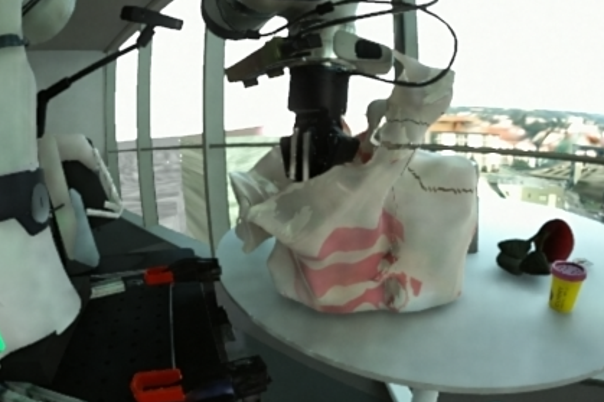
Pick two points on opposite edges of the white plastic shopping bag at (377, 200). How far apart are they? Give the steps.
True span: about 27.2 cm
Endpoints: (235, 228), (477, 181)
Apparent span = sqrt((477 - 235)^2 + (228 - 181)^2) = 247 px
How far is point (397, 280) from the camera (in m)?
0.341
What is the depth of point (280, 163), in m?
0.483
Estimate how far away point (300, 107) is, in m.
0.341
